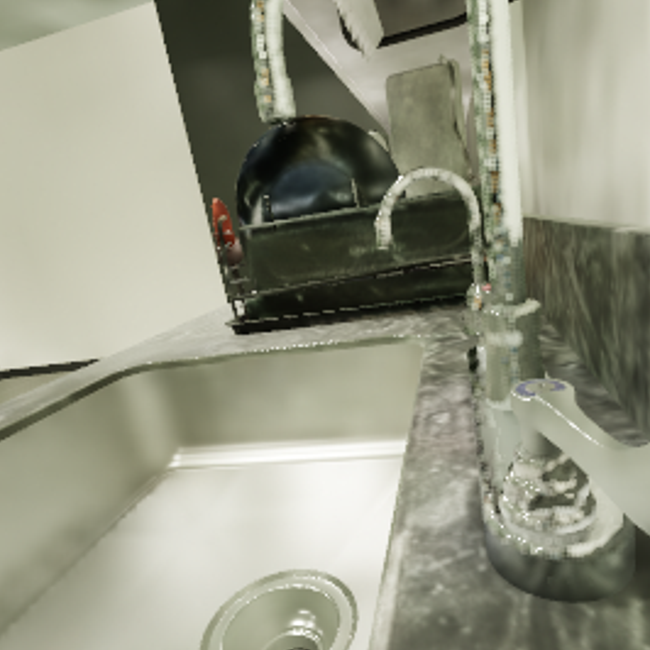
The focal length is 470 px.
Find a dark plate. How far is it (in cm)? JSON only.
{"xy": [301, 150], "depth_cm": 58.6}
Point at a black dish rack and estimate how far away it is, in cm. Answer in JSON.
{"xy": [338, 243], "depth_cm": 62.8}
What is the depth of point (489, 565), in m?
0.174
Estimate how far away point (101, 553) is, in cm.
47.3
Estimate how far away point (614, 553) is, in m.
0.149
